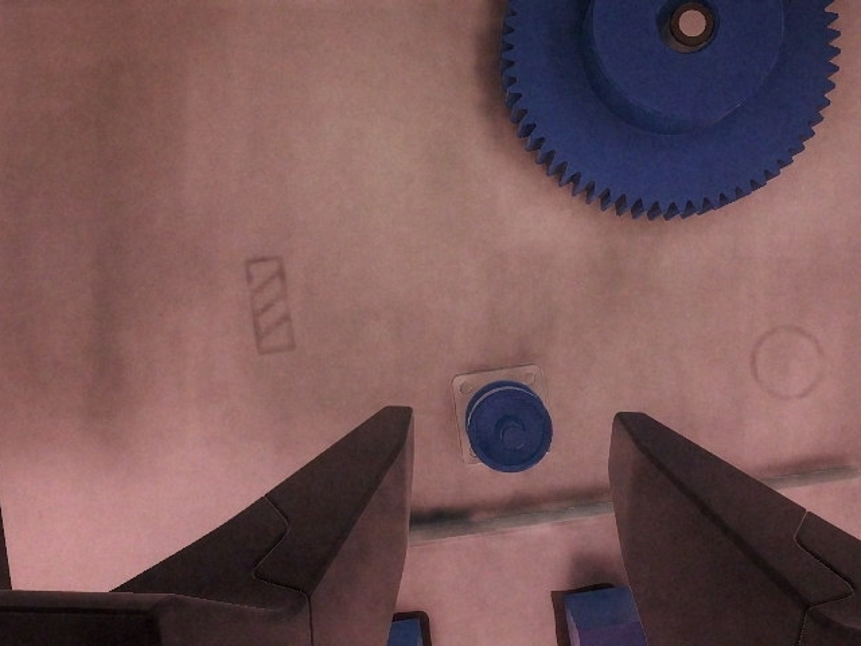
1. Tell me the gap between the fingertips and the point at (4, 241).
11.0 cm.
2. Tell me how much farther the gripper must advance to line up with the point at (628, 197).
4.0 cm.
3. How far do I need to slide sideways to line up with the point at (628, 197)?
Right: 2.3 cm.
4. Tell me whether the hand should shift up or down, as the wrist camera sees it, to point at the point at (628, 197).
Up.
